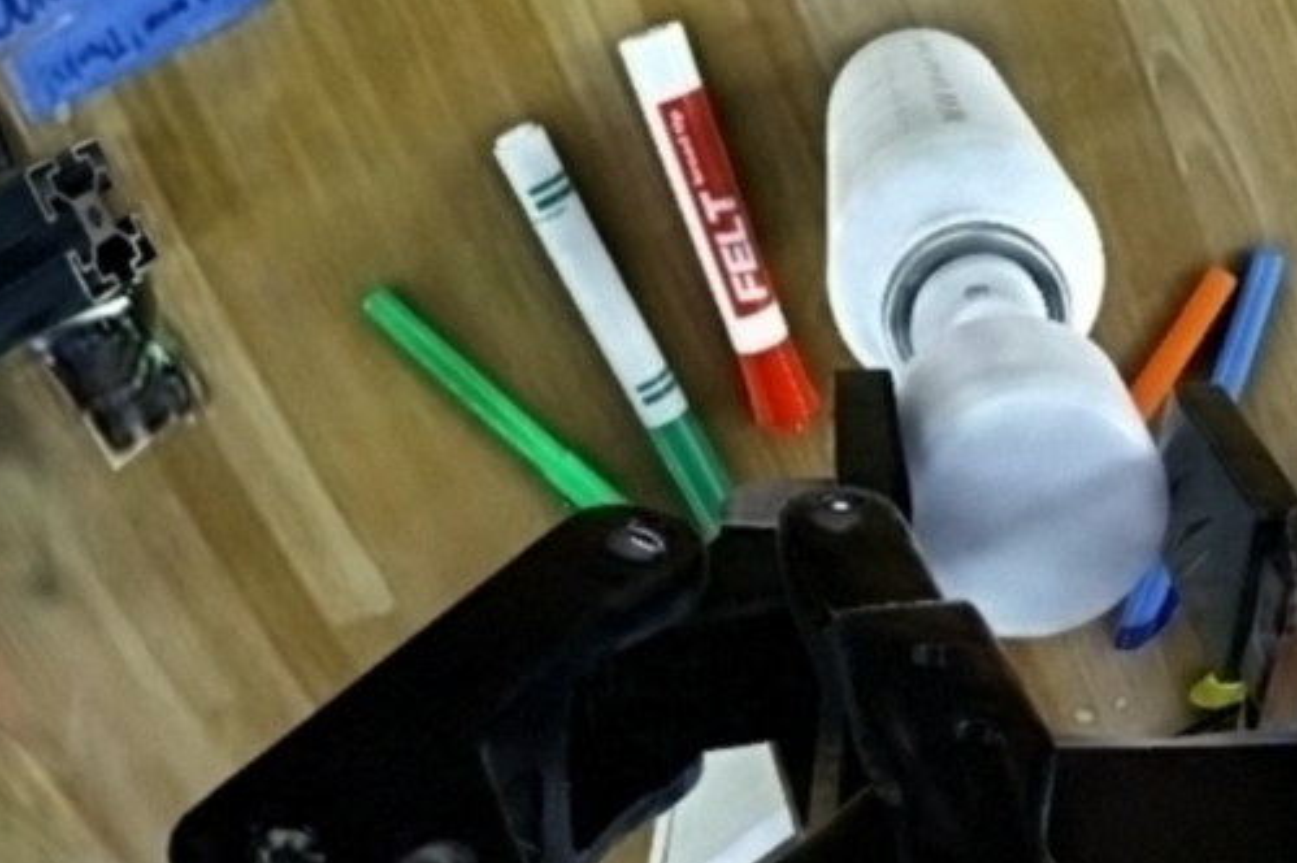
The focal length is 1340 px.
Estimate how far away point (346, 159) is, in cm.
37.4
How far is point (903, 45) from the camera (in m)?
0.332
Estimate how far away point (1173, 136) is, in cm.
36.4
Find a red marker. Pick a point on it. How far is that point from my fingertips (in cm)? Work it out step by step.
Where the fingertips would meet: pixel (1015, 443), depth ≈ 16.8 cm
Red marker: pixel (687, 118), depth ≈ 35.0 cm
Ahead = object depth − fingertip depth = 35.0 − 16.8 = 18.2 cm
Right of the fingertips ≈ -5.6 cm
Down from the fingertips ≈ -5.8 cm
Distance = √(ahead² + right² + down²) = √(18.2² + (-5.6)² + (-5.8)²) = 19.9 cm
